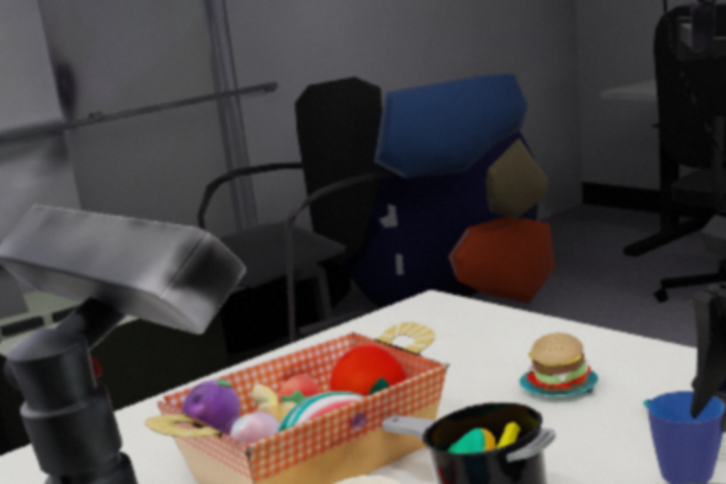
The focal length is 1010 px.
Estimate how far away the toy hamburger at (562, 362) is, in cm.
128.7
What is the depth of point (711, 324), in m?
0.968
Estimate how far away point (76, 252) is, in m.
0.456
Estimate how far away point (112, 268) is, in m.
0.428
